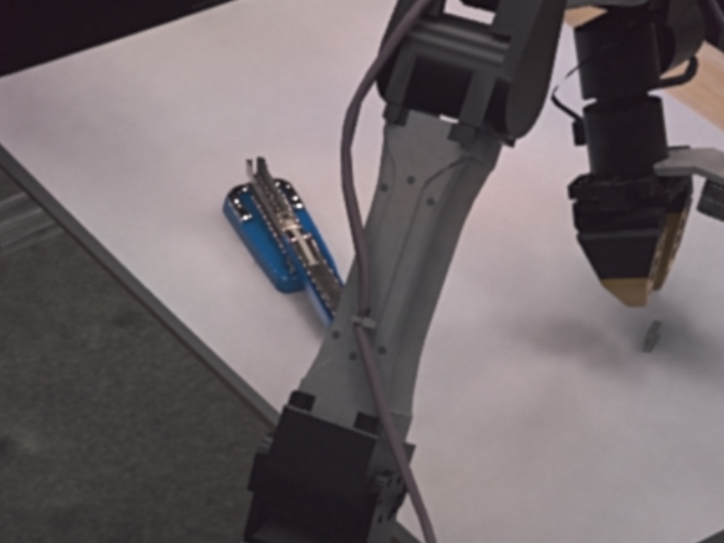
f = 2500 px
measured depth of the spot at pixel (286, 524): 5.1 ft
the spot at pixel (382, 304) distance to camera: 4.9 ft
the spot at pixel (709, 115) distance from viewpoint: 6.9 ft
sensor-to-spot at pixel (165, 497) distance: 8.8 ft
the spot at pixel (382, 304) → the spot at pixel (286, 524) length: 0.5 ft
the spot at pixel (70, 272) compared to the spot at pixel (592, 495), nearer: the spot at pixel (592, 495)
